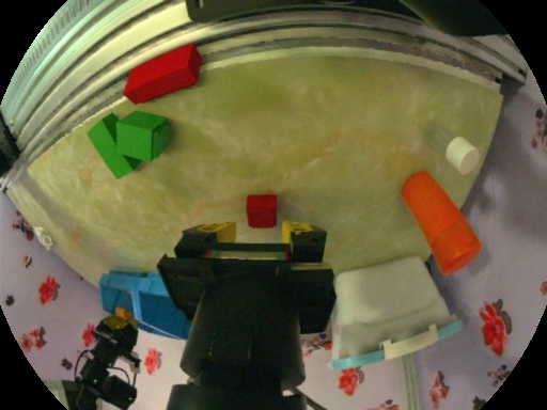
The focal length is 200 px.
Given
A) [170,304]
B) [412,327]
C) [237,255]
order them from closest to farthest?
[237,255] → [412,327] → [170,304]

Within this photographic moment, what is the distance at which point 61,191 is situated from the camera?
8.22 inches

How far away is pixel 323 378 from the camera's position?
45.0 cm

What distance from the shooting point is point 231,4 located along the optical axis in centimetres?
8.4

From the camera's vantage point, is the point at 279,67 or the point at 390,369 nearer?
the point at 279,67

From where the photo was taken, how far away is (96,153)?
0.17m

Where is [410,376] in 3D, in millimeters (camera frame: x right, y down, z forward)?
(431, 538, 355)

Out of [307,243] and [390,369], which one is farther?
[390,369]

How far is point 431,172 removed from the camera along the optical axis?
195mm

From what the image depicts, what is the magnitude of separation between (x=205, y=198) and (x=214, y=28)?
177 mm

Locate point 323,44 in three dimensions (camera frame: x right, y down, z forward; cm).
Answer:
(4.4, -14.4, 13.5)

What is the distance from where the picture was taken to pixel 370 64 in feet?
0.41

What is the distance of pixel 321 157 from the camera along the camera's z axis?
0.19 metres

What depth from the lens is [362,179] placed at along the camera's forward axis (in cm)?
20.7

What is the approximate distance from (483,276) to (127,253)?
0.71 metres

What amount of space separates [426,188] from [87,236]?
23.03 inches

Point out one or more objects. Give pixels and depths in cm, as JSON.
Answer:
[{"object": "small red toy brick", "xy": [267, 203], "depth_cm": 21.1}, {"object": "orange bottle", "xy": [421, 189], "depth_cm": 17.8}]

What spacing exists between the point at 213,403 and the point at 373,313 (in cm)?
31.4
